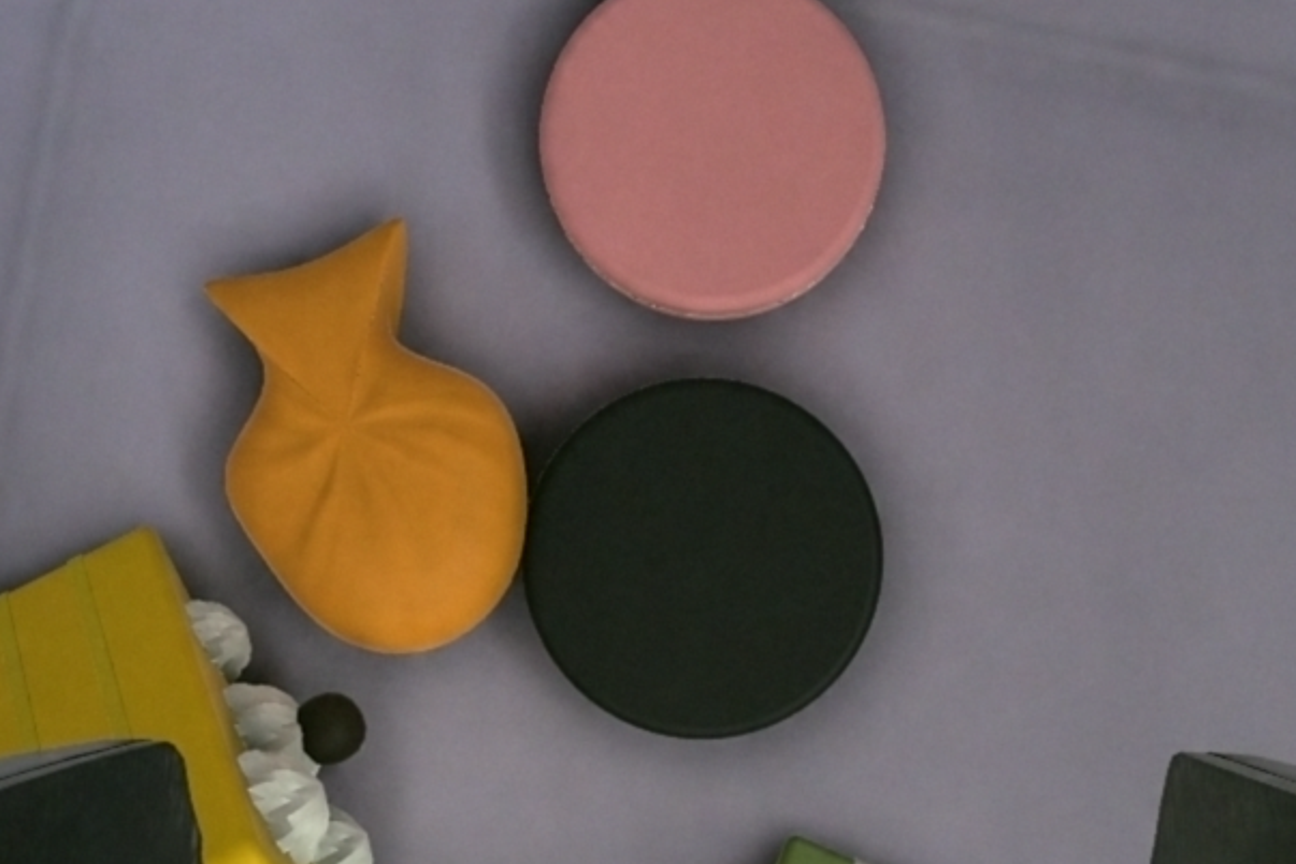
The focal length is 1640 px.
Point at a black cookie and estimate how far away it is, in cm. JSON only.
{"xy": [652, 574], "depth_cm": 21.0}
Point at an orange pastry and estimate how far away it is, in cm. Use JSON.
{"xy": [392, 564], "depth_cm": 20.3}
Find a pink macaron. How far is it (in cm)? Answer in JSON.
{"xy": [742, 196], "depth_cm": 21.0}
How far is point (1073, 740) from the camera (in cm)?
22.3
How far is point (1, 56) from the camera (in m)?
0.211
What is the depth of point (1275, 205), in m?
0.222
